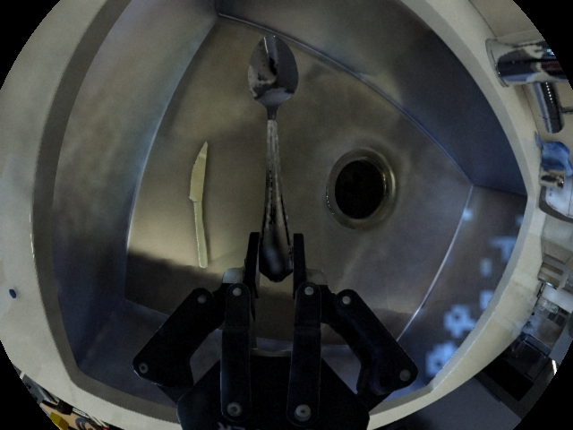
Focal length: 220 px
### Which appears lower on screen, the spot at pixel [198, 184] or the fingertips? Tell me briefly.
The fingertips are lower in the photo.

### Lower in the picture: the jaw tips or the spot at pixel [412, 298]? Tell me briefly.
The spot at pixel [412, 298] is lower in the picture.

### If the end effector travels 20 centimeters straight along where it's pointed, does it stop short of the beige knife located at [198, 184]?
nope

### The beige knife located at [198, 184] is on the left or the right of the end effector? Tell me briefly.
Relative to the gripper, the beige knife located at [198, 184] is on the left.

